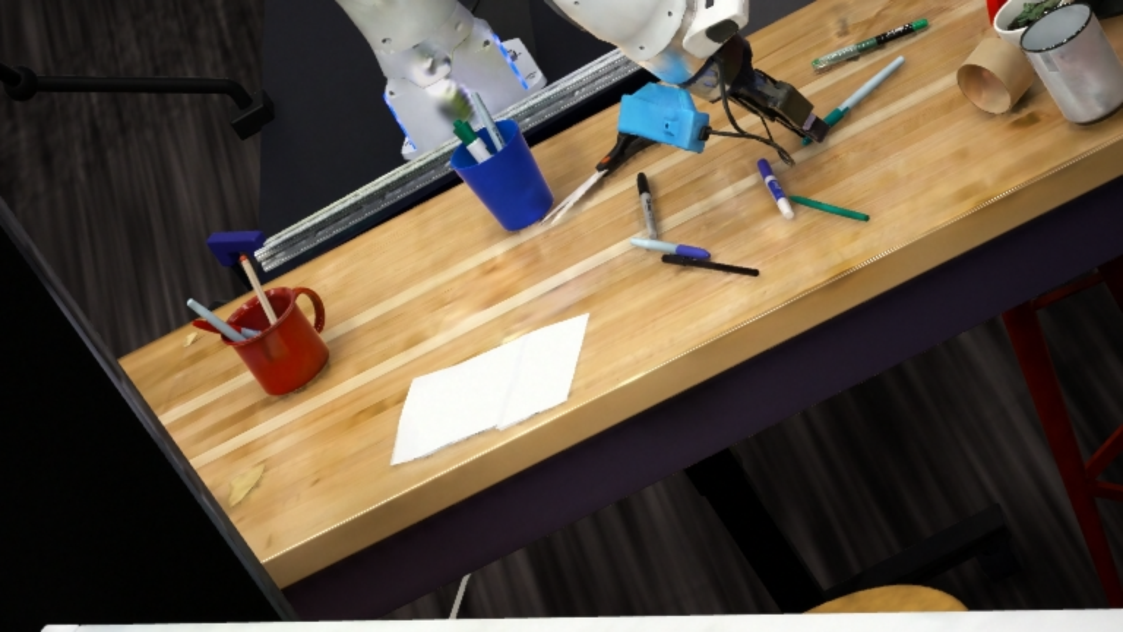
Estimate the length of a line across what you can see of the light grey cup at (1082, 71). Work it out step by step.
Physical size ≈ 11.8 cm
Edge pixels: (1046, 11), (1109, 116)
Size in the image = √((1109 − 1046)² + (116 − 11)²) = 122 px
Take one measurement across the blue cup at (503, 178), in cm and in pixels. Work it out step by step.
Physical size ≈ 7.3 cm
Edge pixels: (479, 198), (533, 155)
Size in the image = √((533 − 479)² + (198 − 155)²) = 69 px
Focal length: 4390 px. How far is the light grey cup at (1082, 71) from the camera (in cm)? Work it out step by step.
Depth = focal length × physical size / size in the image = 4390 × 11.8 / 122 = 424.6 cm
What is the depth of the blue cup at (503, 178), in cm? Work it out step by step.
Depth = focal length × physical size / size in the image = 4390 × 7.3 / 69 = 464.4 cm
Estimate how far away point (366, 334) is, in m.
4.612
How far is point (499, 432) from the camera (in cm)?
428.0
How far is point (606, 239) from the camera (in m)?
4.493
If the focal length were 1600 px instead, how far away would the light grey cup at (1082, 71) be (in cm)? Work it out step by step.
Depth = focal length × physical size / size in the image = 1600 × 11.8 / 122 = 154.8 cm
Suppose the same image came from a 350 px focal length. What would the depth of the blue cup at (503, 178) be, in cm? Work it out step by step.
Depth = focal length × physical size / size in the image = 350 × 7.3 / 69 = 37.0 cm
